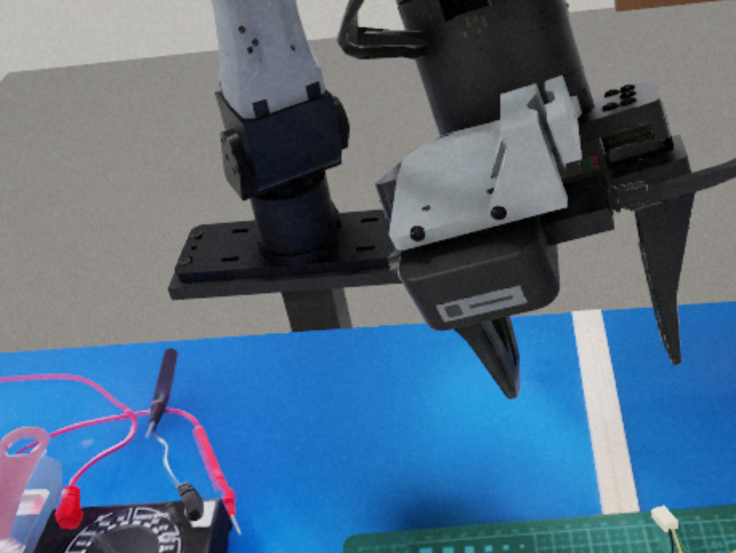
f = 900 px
Seen from the camera, the red test plug near (71, 505) lies at a depth of 0.517 m.
Of the point at (606, 140) and the black test probe near (159, 393), the camera is farther from the black test probe near (159, 393).
Measured from the camera, the closer of the point at (307, 103) and the point at (598, 137) is the point at (598, 137).
In camera coordinates, the red test probe near (215, 468) has a depth of 0.567 m.
The estimated depth of the point at (295, 238) from the camera is 0.696 m.
From the look of it, the point at (299, 42) is 0.597 m from the camera.
Taking depth into account, the black test probe near (159, 393) and the red test plug near (71, 505) are 0.121 m apart.
The distance from the camera to the point at (37, 433) is 0.572 m.
